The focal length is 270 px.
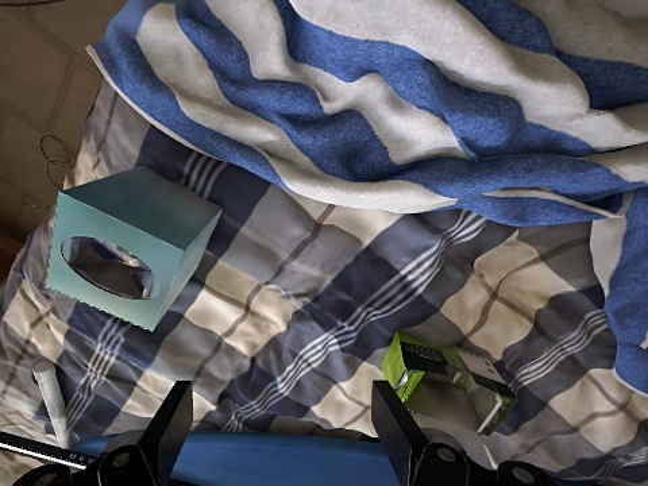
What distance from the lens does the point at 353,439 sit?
1.913 ft

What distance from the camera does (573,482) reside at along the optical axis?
0.62 metres

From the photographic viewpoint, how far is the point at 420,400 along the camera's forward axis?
1.368 feet

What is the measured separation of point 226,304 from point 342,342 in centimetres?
19.3

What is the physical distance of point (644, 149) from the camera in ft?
0.94

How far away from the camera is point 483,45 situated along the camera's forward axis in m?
0.21

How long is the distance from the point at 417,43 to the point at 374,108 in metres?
0.06

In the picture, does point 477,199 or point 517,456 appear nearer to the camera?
point 477,199

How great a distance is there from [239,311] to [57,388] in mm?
419

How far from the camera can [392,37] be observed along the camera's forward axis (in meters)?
0.22

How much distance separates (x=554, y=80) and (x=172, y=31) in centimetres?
32.8

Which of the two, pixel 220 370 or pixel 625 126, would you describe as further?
pixel 220 370

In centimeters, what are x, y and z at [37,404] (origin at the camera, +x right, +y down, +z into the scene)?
(-62.7, 35.2, 48.4)

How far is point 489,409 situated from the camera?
0.41 m

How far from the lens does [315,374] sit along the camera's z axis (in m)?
0.48

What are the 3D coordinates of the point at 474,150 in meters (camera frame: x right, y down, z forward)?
(0.127, -0.082, 0.268)

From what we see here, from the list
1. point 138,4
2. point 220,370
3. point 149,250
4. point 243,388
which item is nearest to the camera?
point 149,250
